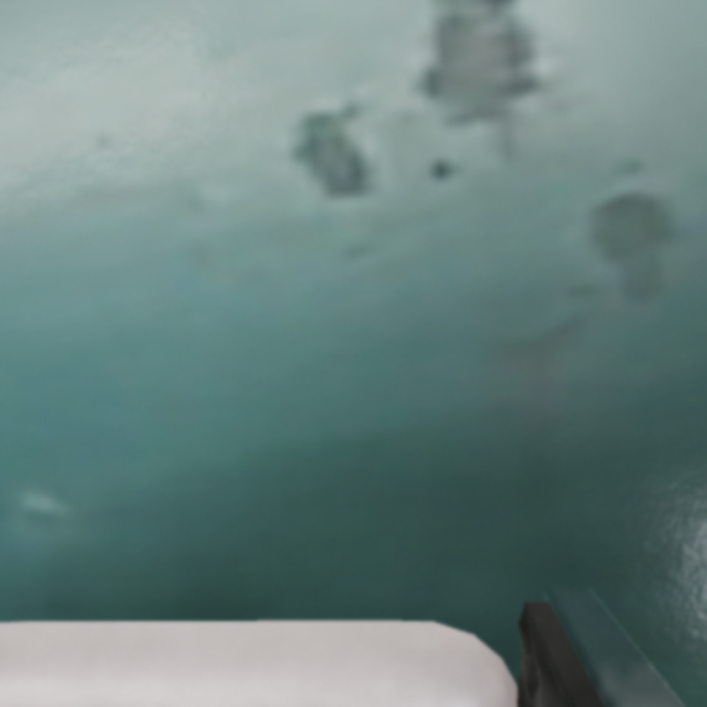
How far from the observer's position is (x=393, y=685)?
102 millimetres

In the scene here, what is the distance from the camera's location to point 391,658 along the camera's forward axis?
10.2 centimetres

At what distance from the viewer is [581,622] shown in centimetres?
9.7

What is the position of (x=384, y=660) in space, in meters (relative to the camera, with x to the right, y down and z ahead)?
(0.003, 0.026, 0.102)

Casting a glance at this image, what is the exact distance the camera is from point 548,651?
0.305ft

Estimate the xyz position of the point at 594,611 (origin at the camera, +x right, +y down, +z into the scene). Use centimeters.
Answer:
(2.0, 2.1, 10.0)

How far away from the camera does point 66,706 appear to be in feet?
0.330

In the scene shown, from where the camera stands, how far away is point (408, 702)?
102mm

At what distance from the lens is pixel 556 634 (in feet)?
0.316

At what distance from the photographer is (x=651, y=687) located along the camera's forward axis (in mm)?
85

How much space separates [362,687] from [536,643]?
1.5 centimetres

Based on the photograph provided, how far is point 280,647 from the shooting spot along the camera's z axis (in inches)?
4.02

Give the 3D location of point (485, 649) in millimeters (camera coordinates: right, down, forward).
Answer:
(11, 25, 104)
